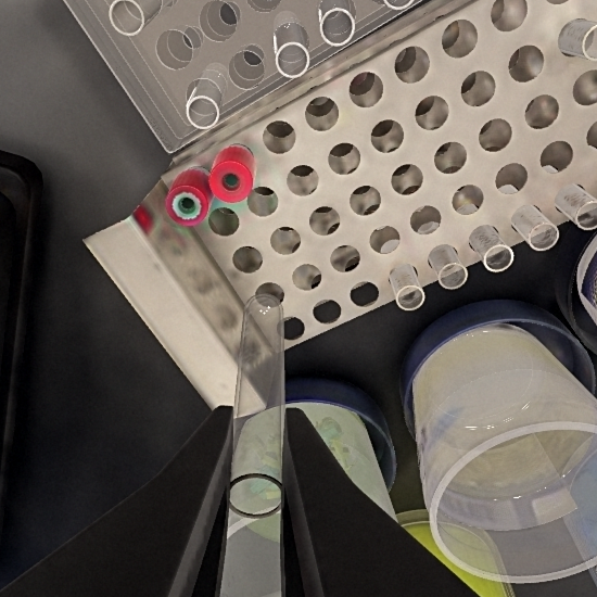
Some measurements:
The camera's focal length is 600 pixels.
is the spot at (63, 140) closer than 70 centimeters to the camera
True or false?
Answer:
True
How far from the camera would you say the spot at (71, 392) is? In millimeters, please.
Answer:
~364 millimeters
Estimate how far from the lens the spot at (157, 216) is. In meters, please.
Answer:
~0.227 meters
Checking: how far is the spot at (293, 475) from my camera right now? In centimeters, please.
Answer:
~8.6 centimeters
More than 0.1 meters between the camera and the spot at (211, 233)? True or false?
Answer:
True
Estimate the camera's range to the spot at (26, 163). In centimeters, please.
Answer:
~28.5 centimeters
